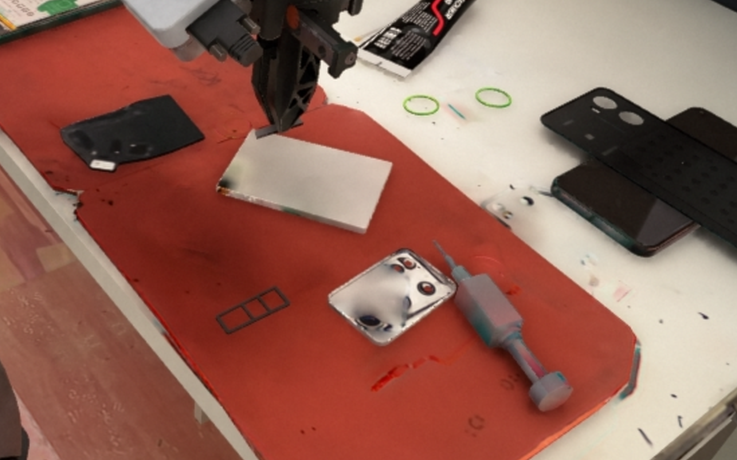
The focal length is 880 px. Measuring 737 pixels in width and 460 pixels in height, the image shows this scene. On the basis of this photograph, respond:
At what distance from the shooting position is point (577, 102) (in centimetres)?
60.7

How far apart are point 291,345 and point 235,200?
0.350 ft

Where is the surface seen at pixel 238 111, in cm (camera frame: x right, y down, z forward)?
(-8.3, -7.5, 55.1)

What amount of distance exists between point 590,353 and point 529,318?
0.033 meters

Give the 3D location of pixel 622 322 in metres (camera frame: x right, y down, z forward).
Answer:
(0.128, 0.047, 0.470)

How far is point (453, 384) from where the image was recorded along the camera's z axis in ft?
1.381

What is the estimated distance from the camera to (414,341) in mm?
436

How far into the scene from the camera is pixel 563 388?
0.409m

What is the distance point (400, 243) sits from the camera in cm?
48.6

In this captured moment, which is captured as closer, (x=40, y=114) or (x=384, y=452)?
(x=384, y=452)

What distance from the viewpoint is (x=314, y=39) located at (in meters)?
0.397

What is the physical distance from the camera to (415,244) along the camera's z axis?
487 millimetres

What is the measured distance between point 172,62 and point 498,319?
0.951 feet

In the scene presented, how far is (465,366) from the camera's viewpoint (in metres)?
0.430

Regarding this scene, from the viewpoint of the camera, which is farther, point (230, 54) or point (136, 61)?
point (136, 61)

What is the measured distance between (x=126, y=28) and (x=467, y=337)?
0.333m
